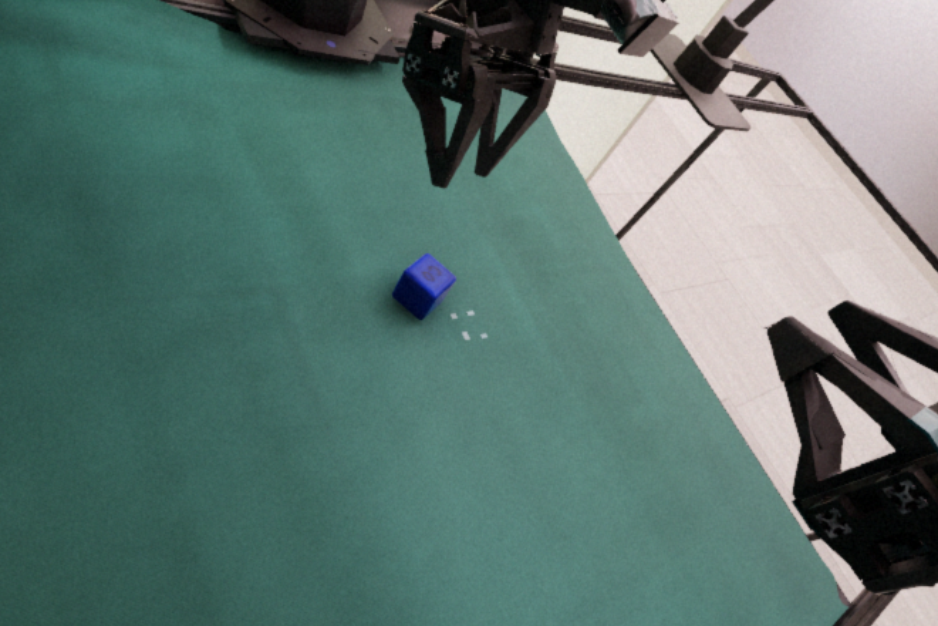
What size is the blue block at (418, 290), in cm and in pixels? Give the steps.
Actual size ≈ 5.3 cm
Edges: (405, 307), (441, 264)
Size in pixels = √((441 - 405)² + (307 - 264)²) = 56 px
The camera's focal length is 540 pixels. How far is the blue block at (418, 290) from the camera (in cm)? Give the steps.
Depth = focal length × actual size / size in pixels = 540 × 5.3 / 56 = 51.1 cm
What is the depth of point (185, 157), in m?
0.494
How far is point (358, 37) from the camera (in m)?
0.667
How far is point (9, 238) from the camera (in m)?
0.390
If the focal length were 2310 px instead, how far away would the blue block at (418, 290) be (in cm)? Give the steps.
Depth = focal length × actual size / size in pixels = 2310 × 5.3 / 56 = 218.6 cm
